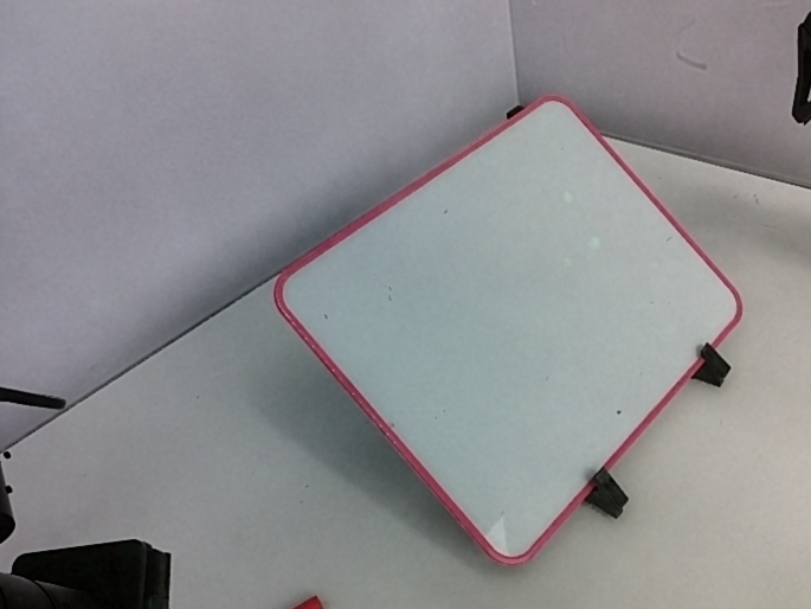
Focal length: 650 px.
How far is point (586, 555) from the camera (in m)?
0.498
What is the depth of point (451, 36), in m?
0.938
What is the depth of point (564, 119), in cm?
61.5
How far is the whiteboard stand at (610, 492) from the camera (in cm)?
48.8
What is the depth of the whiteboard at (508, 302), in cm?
53.7
